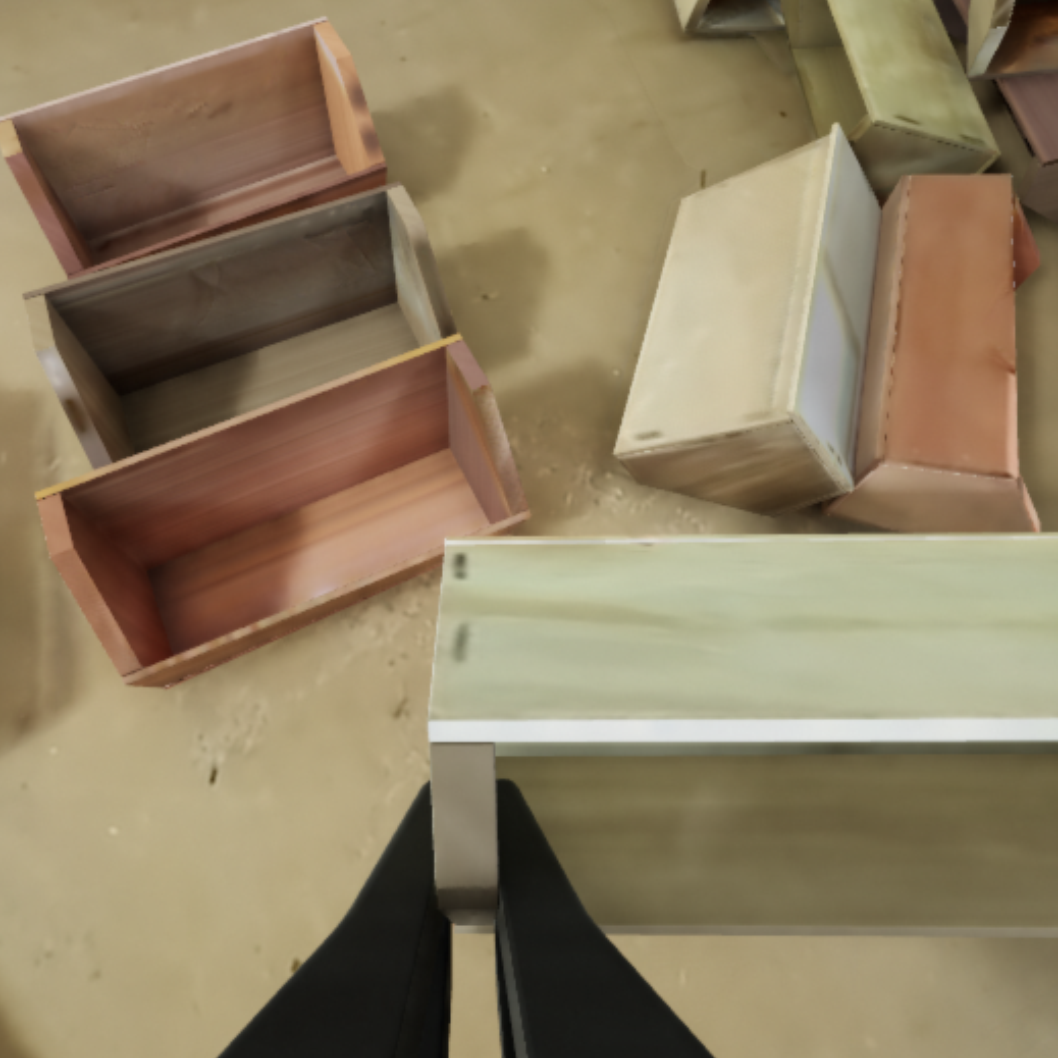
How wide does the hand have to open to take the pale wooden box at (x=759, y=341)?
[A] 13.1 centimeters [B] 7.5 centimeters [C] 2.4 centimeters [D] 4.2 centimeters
B
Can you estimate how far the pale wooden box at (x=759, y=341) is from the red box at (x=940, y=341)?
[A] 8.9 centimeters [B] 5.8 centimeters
B
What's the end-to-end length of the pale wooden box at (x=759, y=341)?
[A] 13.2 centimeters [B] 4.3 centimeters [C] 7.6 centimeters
A
